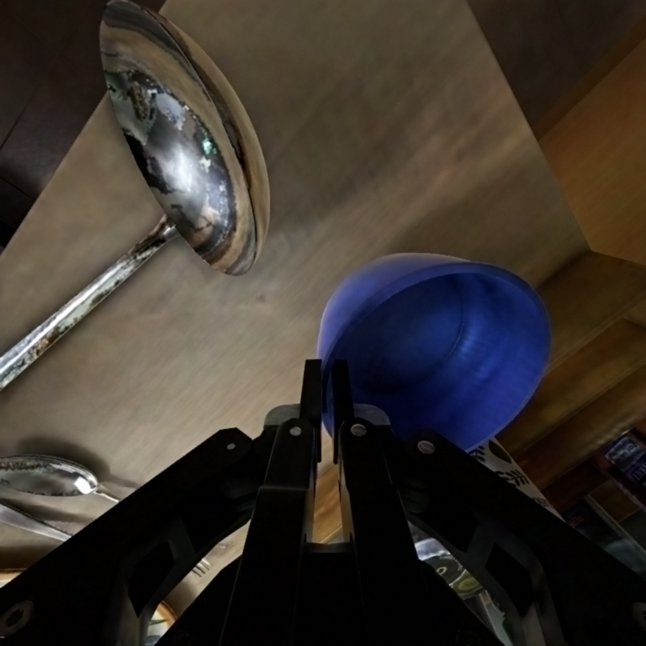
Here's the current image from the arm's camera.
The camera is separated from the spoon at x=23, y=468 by 0.23 m.
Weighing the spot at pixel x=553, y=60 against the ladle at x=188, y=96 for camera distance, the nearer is the ladle at x=188, y=96.
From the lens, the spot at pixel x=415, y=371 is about 0.20 m away.
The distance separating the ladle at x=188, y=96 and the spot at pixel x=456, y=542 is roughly 0.19 m.
